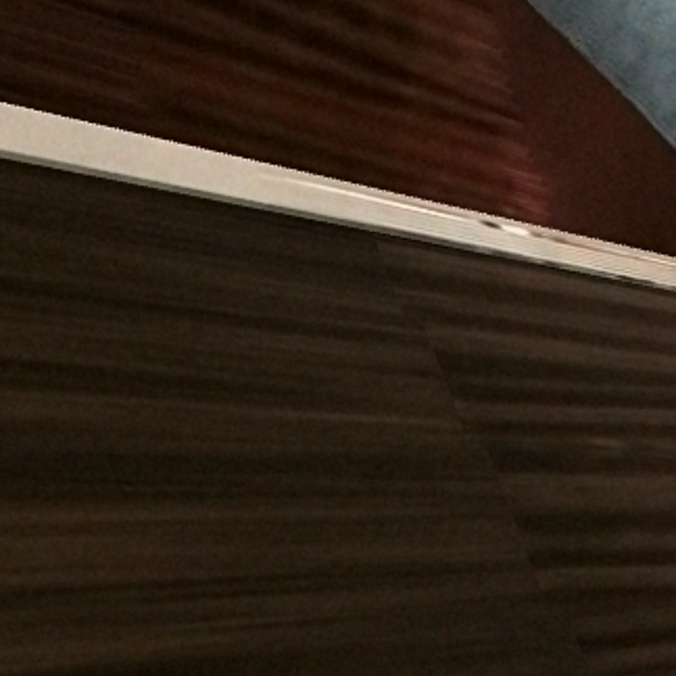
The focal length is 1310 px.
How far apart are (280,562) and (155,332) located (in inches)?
5.12

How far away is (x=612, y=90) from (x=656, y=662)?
99.9 cm

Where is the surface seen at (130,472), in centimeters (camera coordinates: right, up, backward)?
(-9.1, -6.0, -60.9)

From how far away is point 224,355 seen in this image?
2.250 feet

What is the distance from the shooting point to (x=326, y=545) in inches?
25.72

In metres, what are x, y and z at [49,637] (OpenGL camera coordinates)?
(-0.112, -0.117, -0.541)

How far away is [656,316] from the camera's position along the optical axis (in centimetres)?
98.5

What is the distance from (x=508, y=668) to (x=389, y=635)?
0.250 ft

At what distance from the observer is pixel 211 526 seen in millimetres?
619

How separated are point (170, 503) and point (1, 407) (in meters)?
0.09

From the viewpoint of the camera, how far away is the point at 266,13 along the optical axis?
129.7cm

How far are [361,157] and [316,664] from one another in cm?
91.5

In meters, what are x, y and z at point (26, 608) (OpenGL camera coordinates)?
(-0.121, -0.106, -0.542)

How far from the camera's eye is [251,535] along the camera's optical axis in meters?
0.63

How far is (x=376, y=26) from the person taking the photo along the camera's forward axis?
4.493ft

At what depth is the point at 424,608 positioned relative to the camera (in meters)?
0.67

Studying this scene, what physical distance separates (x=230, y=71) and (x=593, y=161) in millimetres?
543

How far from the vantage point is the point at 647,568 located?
797mm
